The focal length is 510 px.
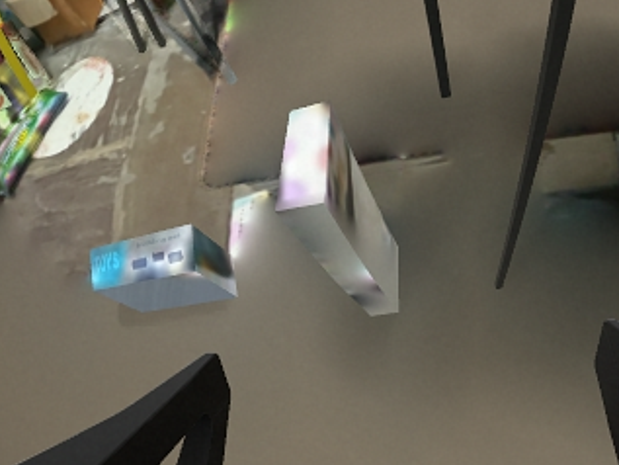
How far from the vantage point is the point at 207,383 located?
108 mm

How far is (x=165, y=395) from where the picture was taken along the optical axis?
3.60 inches

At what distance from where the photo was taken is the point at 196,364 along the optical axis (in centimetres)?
10.8

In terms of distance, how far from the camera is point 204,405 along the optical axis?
0.104m

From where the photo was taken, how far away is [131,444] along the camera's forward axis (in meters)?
0.076

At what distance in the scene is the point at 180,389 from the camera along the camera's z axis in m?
0.095

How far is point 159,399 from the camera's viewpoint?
9.0 cm

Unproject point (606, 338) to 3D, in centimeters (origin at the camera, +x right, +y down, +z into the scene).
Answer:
(6.5, 2.5, 9.8)

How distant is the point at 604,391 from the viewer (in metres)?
0.099

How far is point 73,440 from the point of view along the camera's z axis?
0.073 metres
